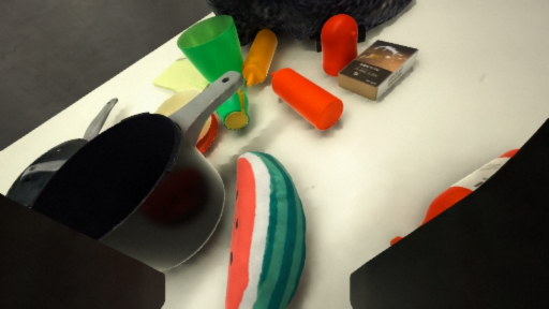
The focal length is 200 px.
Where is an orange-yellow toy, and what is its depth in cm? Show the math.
Location: (269, 41)
Endpoints: (247, 54), (271, 62)
Span in the image = √((271 - 247)² + (62 - 54)²) = 25 px
True span ≈ 3.4 cm
Distance from the camera = focal length · true span / span in the image = 200 · 3.4 / 25 = 27.2 cm
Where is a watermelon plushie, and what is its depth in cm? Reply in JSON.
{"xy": [255, 262], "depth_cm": 11.6}
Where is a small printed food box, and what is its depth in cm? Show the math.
Location: (370, 84)
Endpoints: (351, 92), (401, 45)
Span in the image = √((401 - 351)² + (92 - 45)²) = 69 px
True span ≈ 7.8 cm
Distance from the camera = focal length · true span / span in the image = 200 · 7.8 / 69 = 22.6 cm
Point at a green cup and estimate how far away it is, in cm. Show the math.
Location: (222, 56)
Endpoints: (187, 59), (240, 46)
Span in the image = √((240 - 187)² + (59 - 46)²) = 55 px
True span ≈ 6.8 cm
Distance from the camera = focal length · true span / span in the image = 200 · 6.8 / 55 = 24.7 cm
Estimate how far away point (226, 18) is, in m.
0.262
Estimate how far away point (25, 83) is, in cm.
52.5
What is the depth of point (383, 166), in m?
0.175
